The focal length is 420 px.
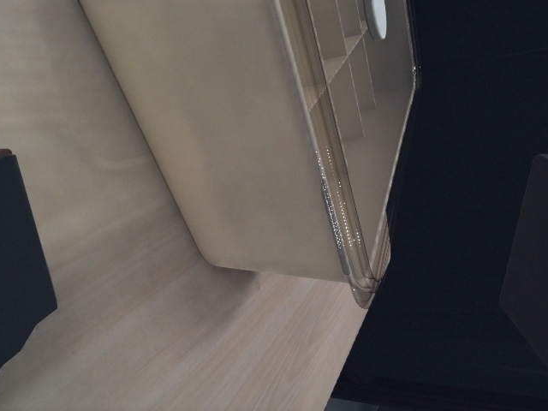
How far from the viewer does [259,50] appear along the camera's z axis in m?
0.138

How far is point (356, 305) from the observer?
1.518ft

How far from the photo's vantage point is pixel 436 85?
1.387 m

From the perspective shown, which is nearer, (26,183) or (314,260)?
(26,183)

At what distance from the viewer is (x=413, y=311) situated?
1738 mm

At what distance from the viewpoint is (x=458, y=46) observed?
4.249ft

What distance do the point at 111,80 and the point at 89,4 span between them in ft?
0.090

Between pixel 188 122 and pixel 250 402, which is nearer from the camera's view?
pixel 188 122

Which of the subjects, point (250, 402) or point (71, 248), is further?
point (250, 402)

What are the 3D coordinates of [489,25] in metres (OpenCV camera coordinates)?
(0.625, -0.524, 1.245)

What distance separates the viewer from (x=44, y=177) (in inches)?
5.49

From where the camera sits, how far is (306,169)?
0.518ft

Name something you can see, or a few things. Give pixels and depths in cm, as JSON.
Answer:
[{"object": "clear plastic lid", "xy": [351, 118], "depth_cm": 18.9}]

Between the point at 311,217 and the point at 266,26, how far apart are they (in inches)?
2.90

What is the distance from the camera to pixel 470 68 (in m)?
1.343

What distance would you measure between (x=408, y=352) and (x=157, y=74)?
186.2 cm

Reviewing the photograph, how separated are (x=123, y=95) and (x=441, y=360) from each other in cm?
186.5

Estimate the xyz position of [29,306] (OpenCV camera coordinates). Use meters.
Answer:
(-0.037, 0.015, 0.063)
